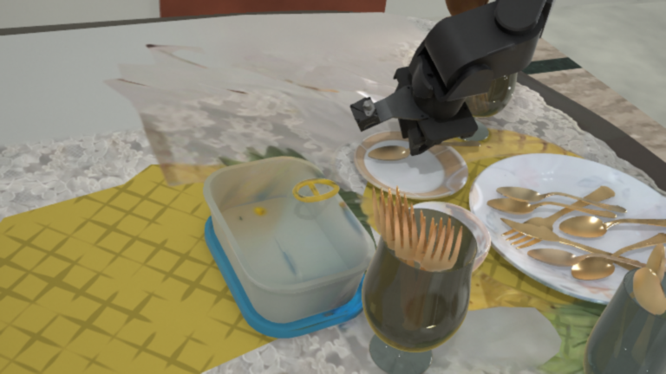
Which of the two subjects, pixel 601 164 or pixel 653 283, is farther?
pixel 601 164

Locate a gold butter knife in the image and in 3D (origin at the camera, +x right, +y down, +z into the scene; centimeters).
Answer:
(538, 235), at (23.0, 5.4, 76.5)

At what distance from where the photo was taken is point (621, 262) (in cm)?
75.1

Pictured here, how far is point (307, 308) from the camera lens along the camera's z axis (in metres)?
0.63

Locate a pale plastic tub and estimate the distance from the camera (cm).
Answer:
(294, 202), 76.3 cm

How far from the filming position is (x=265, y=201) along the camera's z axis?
0.76 metres

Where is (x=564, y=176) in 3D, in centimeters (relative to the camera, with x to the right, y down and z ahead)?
(29.5, -1.4, 87.5)

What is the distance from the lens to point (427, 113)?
30.29 inches

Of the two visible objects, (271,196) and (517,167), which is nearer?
(271,196)

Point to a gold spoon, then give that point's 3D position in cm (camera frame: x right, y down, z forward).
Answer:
(387, 151), at (6.9, -4.6, 87.9)

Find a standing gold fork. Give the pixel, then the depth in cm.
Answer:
[400,251], 51.5 cm

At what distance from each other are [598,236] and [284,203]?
35.8 cm

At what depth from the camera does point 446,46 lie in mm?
696

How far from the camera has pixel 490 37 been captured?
68.9 cm

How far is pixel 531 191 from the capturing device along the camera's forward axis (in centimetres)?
83.7

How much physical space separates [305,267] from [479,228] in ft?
0.65

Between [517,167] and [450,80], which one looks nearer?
[450,80]

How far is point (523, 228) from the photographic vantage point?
0.77 m

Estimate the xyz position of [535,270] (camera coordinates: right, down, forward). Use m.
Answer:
(0.212, 0.088, 0.718)

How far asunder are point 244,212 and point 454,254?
0.31 m

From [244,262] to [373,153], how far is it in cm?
30.5
